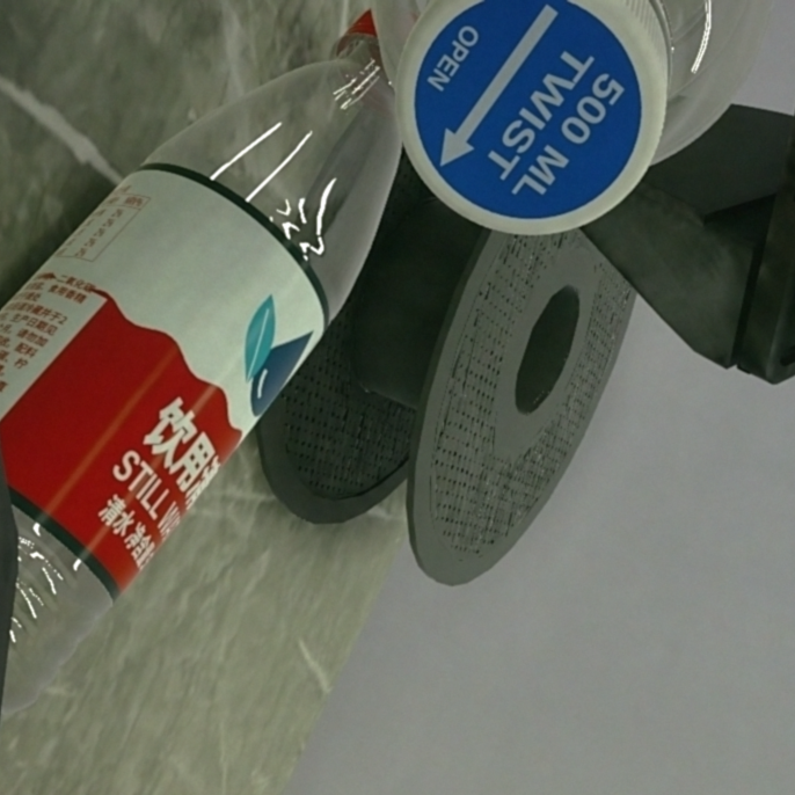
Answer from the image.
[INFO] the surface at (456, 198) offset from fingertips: Left: 1 centimeter, up: 0 centimeters, forward: 7 centimeters
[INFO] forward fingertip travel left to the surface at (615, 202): 7 centimeters
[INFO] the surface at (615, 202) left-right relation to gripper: Right
